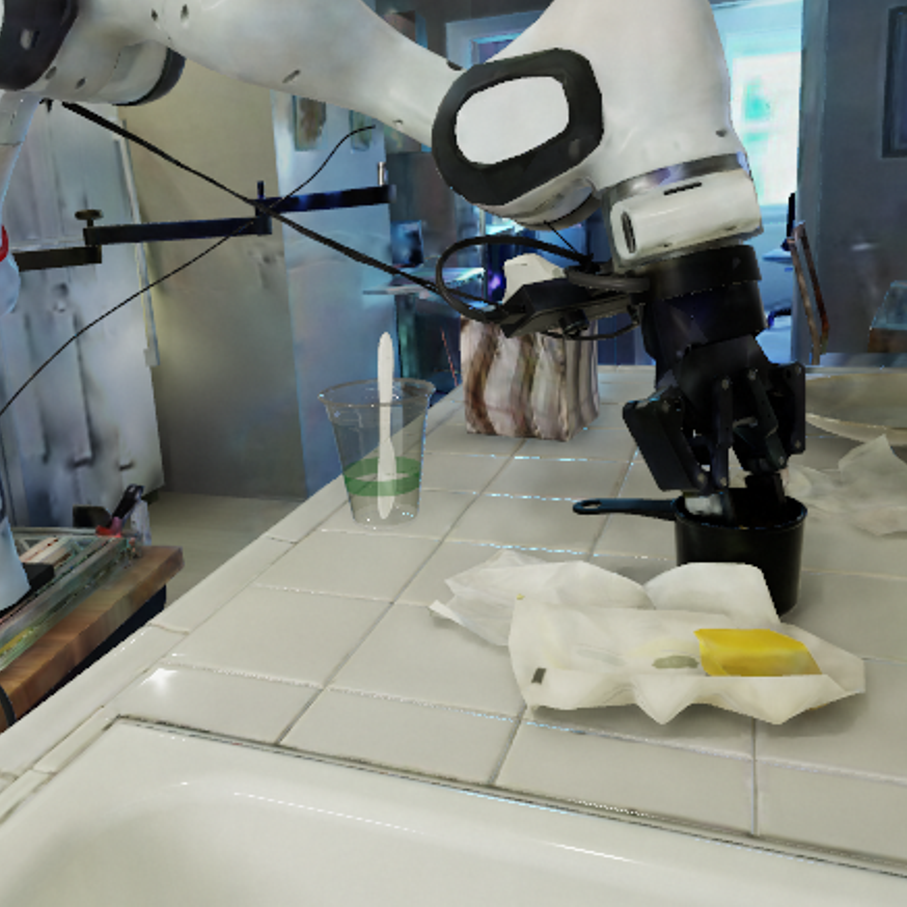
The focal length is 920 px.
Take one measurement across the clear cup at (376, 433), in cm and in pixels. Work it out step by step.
True size: about 13.2 cm
Edges: (376, 378), (376, 531)
Size in pixels = 531 - 378 = 153 px
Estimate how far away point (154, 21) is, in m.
0.665
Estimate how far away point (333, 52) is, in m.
0.671
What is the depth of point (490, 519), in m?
0.745
